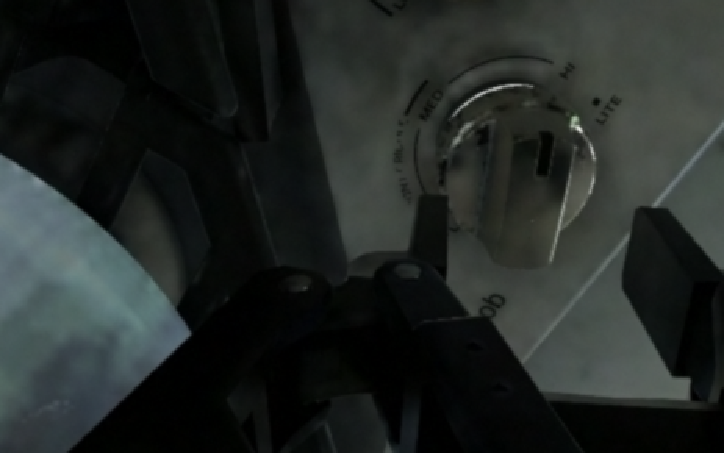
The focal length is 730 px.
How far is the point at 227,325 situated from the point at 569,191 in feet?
0.377

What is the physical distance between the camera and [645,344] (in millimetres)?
251

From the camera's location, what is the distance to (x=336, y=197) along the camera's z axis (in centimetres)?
21.6

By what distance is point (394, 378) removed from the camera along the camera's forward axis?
0.128 meters

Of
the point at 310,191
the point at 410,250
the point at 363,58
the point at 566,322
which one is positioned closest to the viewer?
the point at 410,250

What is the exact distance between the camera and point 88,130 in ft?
0.802

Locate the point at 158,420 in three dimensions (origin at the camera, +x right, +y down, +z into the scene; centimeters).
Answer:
(-2.5, 2.4, 9.0)

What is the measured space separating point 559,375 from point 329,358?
157 millimetres

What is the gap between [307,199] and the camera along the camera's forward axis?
22.0 centimetres

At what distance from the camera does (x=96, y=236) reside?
0.164 m

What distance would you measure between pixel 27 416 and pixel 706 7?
18.5cm

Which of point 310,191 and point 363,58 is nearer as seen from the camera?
point 363,58

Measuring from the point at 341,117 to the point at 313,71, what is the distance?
1.5 centimetres

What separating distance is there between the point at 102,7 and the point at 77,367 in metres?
0.100

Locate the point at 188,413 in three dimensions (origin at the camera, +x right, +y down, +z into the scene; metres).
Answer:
(-0.022, 0.023, 0.091)

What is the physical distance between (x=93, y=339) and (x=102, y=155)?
0.185 ft

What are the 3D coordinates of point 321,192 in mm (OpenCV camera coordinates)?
(-12, -10, 216)

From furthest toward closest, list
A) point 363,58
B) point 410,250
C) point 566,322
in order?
point 566,322 → point 363,58 → point 410,250

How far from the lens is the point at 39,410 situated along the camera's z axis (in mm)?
117

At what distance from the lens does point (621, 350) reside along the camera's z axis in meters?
0.252

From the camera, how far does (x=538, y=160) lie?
171 mm

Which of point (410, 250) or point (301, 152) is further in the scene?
point (301, 152)
